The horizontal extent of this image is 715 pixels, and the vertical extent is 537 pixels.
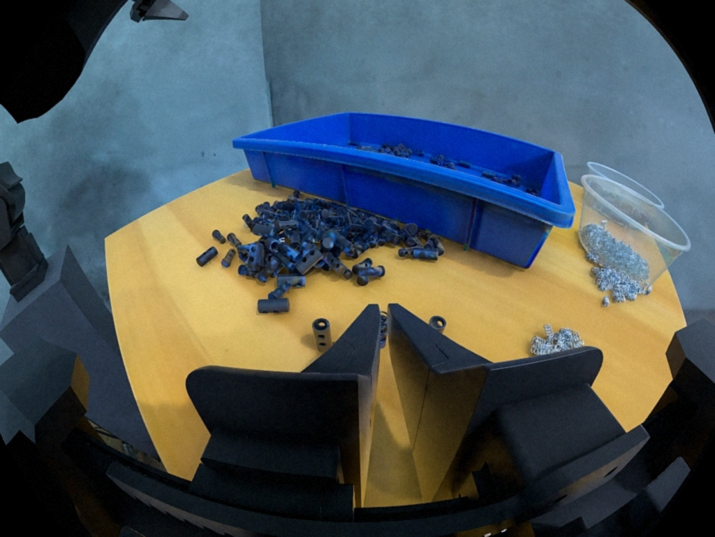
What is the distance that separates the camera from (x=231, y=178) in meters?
0.359

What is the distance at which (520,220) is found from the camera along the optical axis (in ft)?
0.517

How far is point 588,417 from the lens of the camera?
29mm

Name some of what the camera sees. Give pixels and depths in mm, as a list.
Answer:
- clear tub (621,215): 138 mm
- dark grey sleeve (275,305): 151 mm

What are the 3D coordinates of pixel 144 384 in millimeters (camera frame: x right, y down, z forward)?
(-120, 66, 110)

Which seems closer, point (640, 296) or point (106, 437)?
point (640, 296)

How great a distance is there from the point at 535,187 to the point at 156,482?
0.423m

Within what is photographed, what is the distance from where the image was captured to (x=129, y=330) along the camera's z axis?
140 millimetres

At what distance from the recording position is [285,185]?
29.8cm

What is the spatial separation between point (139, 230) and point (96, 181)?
0.553 metres

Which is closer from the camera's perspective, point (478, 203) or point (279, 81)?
point (478, 203)

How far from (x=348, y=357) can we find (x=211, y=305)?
5.35 inches

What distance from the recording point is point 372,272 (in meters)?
0.169

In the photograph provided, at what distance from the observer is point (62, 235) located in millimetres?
438

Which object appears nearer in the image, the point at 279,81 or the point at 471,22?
the point at 471,22

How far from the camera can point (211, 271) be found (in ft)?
0.618

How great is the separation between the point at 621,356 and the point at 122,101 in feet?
3.350

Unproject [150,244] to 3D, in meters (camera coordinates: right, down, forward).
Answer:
(-0.217, -0.025, 0.227)
